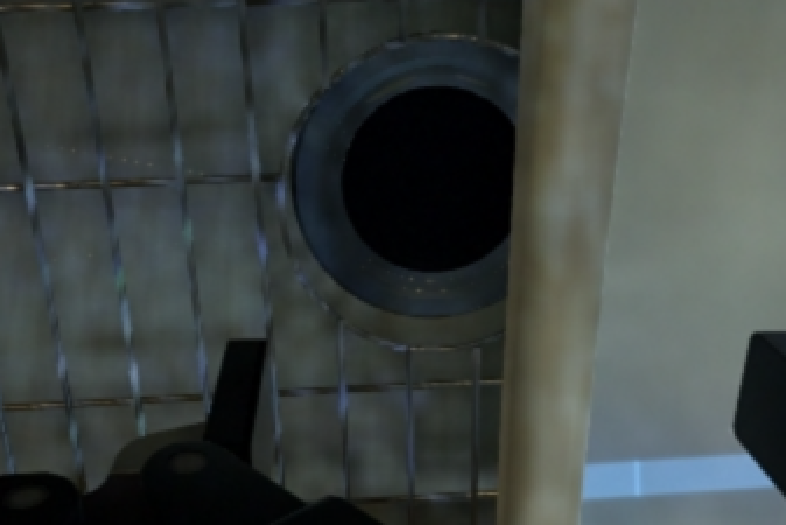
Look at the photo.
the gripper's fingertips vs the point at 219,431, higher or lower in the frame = higher
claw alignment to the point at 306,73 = left by 4cm, up by 3cm
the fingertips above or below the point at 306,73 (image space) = below
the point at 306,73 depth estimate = 34cm
